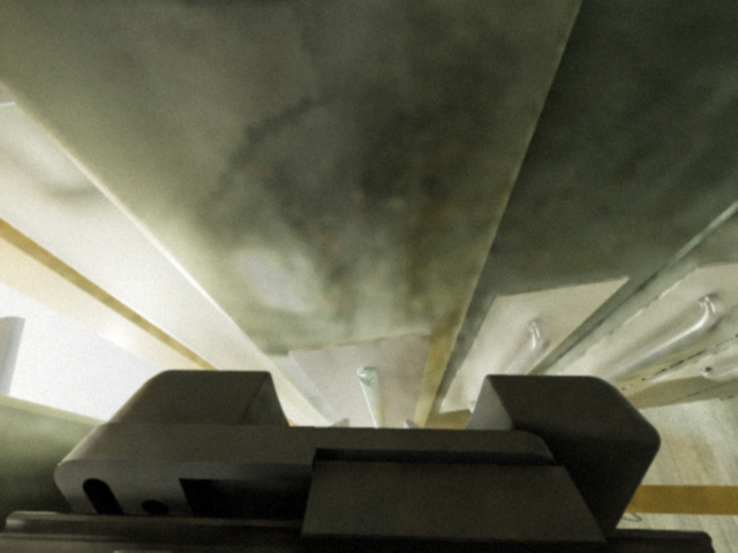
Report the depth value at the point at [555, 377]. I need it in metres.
about 0.048 m

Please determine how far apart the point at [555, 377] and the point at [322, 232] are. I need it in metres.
about 0.052 m

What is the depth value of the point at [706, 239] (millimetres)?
about 112 mm

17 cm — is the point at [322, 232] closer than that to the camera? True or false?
true

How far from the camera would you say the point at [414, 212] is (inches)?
about 2.7 in

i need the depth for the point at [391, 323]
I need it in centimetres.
about 11.1 cm

